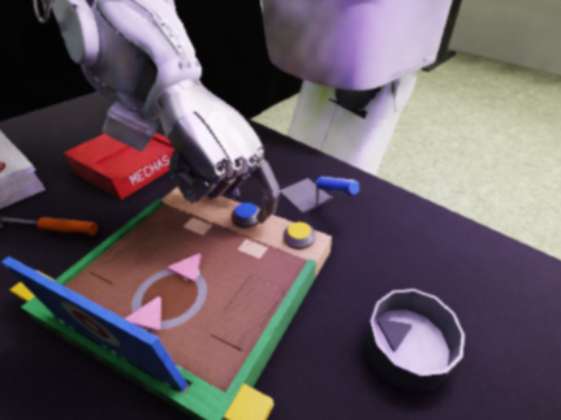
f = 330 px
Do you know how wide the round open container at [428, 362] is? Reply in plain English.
That'd be about 0.10 metres.

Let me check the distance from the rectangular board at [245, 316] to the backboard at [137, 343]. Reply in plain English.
~0.13 metres

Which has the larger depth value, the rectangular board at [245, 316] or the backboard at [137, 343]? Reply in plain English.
The more distant is the rectangular board.

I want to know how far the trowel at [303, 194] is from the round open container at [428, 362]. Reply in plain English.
Best guess: 0.32 metres.

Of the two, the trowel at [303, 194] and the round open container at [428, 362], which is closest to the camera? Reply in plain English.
The round open container, it seems.

